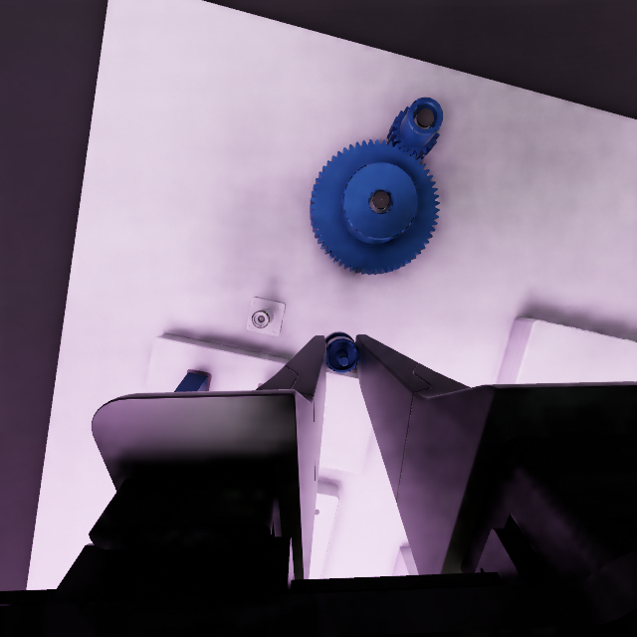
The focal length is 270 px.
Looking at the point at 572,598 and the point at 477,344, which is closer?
the point at 572,598

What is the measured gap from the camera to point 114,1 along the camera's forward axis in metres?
0.127

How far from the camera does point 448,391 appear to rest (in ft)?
0.200

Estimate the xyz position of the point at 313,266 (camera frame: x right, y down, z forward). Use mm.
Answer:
(-3, -27, 141)

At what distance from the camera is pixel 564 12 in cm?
14.0

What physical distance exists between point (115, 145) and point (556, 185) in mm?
224

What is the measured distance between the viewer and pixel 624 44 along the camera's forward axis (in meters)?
0.143

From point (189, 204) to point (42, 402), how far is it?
13.7 cm

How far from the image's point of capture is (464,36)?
14.0cm

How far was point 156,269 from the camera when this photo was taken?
139 mm

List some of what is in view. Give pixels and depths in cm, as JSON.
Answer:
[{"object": "large blue gear", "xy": [357, 236], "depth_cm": 12.7}, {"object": "small blue stepped cylinder", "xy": [339, 348], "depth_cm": 10.5}]

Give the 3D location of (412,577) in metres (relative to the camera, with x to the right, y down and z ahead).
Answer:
(0.013, 0.037, 0.039)

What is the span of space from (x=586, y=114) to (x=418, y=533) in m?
0.206

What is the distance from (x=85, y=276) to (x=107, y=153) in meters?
0.061

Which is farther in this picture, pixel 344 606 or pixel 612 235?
pixel 612 235

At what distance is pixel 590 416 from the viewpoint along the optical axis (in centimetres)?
4.0

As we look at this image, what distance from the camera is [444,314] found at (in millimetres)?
146
